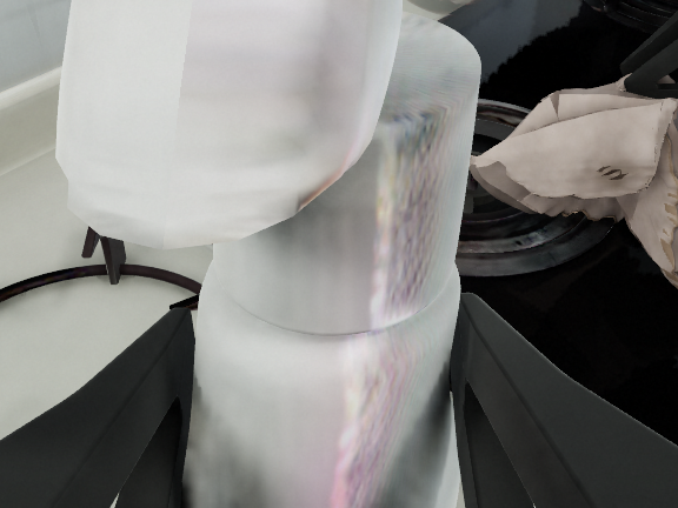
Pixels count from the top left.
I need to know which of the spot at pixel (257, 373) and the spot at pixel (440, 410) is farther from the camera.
spot at pixel (440, 410)
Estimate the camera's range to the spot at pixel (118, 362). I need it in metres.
0.102
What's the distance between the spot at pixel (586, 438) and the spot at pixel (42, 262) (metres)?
0.468
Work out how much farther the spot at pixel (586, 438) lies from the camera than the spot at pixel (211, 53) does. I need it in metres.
0.021
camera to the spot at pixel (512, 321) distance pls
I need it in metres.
0.447
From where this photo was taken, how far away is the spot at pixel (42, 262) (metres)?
0.493
